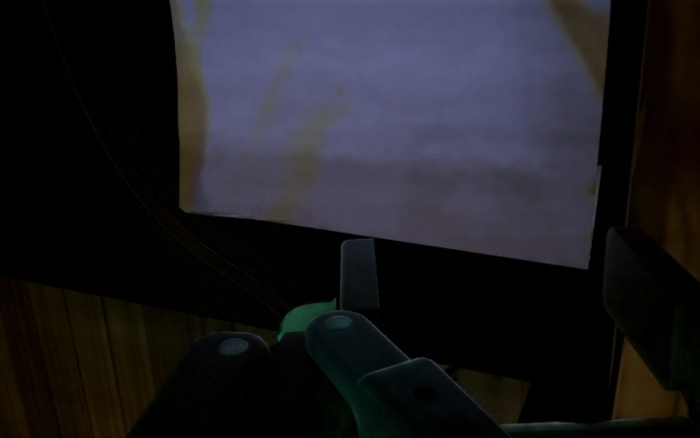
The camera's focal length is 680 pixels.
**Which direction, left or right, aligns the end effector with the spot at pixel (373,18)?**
Left

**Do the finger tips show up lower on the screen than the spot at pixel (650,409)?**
No

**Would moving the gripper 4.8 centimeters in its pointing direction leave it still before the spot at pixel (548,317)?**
Yes

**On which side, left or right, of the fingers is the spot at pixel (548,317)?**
Right

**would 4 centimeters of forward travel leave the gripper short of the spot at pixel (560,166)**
Yes

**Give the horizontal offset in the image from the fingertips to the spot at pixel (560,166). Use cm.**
Right 4.5 centimeters

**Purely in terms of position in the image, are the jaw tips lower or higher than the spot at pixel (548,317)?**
Higher

